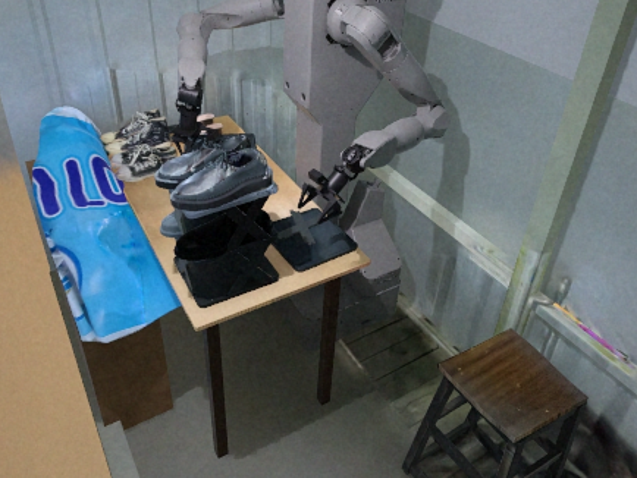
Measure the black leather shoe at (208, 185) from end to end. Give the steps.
Real span: about 27.7 cm
Endpoints: (170, 201), (267, 163)
Apparent span = sqrt((267 - 170)^2 + (201 - 163)^2) = 104 px
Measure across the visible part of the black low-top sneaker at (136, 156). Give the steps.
Real span: about 26.6 cm
Endpoints: (110, 162), (175, 148)
Apparent span = sqrt((175 - 110)^2 + (162 - 148)^2) = 66 px
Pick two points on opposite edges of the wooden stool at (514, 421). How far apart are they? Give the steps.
Real span: about 43.9 cm
Endpoints: (434, 393), (572, 441)
Apparent span = sqrt((572 - 434)^2 + (441 - 393)^2) = 146 px
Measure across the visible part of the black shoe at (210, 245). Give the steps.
Real span: about 10.1 cm
Endpoints: (200, 226), (216, 257)
Apparent span = sqrt((216 - 200)^2 + (257 - 226)^2) = 35 px
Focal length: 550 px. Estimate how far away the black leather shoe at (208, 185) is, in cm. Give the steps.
Depth = focal length * real span / apparent span = 550 * 27.7 / 104 = 146.5 cm
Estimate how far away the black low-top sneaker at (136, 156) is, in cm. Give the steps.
Depth = focal length * real span / apparent span = 550 * 26.6 / 66 = 221.7 cm
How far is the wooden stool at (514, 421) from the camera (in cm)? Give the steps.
Depth = focal length * real span / apparent span = 550 * 43.9 / 146 = 165.4 cm
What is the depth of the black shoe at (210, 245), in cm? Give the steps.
Depth = focal length * real span / apparent span = 550 * 10.1 / 35 = 158.7 cm
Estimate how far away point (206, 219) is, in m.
1.60
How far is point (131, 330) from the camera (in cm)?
175.8
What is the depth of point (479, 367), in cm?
169.1
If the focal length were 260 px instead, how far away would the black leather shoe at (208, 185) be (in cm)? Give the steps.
Depth = focal length * real span / apparent span = 260 * 27.7 / 104 = 69.2 cm
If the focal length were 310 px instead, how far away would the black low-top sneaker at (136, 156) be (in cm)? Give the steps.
Depth = focal length * real span / apparent span = 310 * 26.6 / 66 = 124.9 cm
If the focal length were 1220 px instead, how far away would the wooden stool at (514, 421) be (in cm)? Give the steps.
Depth = focal length * real span / apparent span = 1220 * 43.9 / 146 = 366.8 cm
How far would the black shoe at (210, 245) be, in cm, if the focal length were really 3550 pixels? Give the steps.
Depth = focal length * real span / apparent span = 3550 * 10.1 / 35 = 1024.4 cm
